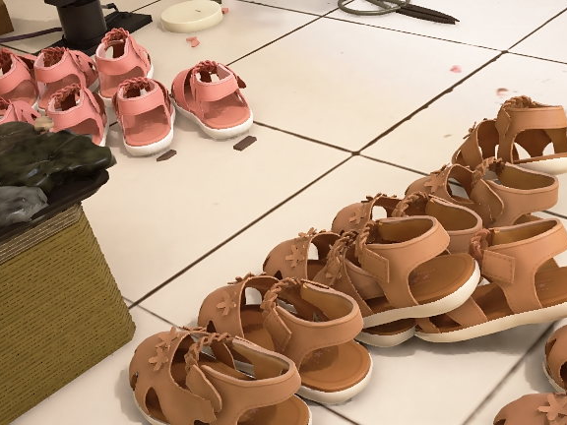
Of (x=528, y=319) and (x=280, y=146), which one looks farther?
(x=280, y=146)

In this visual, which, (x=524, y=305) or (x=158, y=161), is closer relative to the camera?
(x=524, y=305)

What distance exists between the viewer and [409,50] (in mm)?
1133

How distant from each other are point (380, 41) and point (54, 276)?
65.1 cm

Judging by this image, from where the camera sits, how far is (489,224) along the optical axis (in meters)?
0.718

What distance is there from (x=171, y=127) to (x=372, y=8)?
440 millimetres

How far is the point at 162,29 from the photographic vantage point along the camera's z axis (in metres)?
1.317

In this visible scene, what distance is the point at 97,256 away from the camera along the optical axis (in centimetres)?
69.3

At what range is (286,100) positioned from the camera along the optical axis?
1050 mm

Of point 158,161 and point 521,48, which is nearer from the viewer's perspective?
point 158,161

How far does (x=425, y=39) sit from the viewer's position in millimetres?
1157

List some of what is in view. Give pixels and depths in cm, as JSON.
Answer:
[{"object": "brown sandal", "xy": [332, 360], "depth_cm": 62.8}, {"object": "pink sandal", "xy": [232, 112], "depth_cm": 99.9}, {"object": "scissors", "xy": [413, 10], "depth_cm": 123.3}]

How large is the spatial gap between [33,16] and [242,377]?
1002 millimetres

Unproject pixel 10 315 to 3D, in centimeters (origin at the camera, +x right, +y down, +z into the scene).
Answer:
(-19.9, 7.5, 64.4)

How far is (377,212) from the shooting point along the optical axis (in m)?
0.819

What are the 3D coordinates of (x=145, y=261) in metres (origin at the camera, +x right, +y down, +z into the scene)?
(-0.126, 0.044, 0.799)

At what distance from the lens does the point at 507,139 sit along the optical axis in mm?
749

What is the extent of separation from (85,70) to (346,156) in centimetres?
38.7
